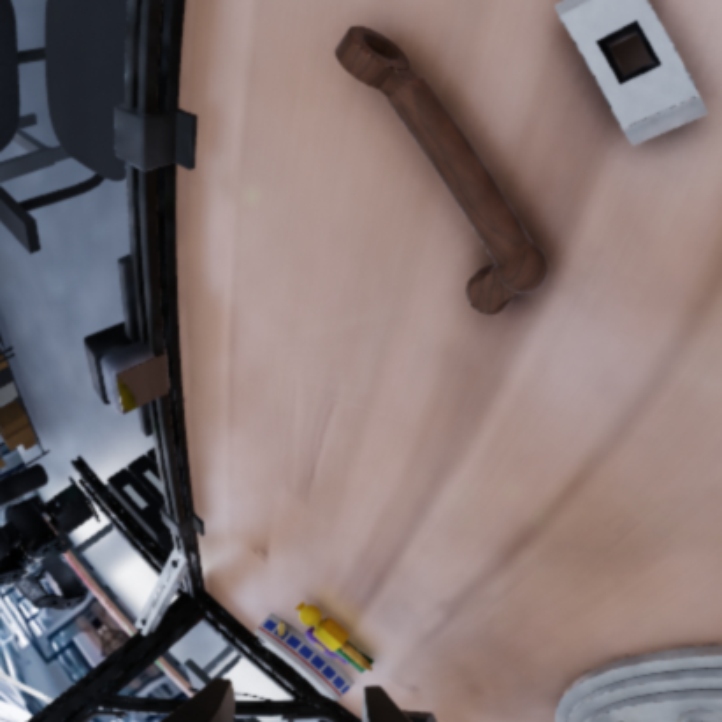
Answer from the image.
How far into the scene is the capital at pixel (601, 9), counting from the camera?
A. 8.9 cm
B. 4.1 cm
A
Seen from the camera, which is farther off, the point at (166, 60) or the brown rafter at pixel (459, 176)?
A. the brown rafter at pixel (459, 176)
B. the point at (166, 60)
B
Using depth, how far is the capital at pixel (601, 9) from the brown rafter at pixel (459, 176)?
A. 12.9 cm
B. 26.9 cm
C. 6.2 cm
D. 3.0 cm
C
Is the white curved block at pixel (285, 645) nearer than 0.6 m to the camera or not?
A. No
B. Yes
B
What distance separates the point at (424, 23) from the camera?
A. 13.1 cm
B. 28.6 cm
A
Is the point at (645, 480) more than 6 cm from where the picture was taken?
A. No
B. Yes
B
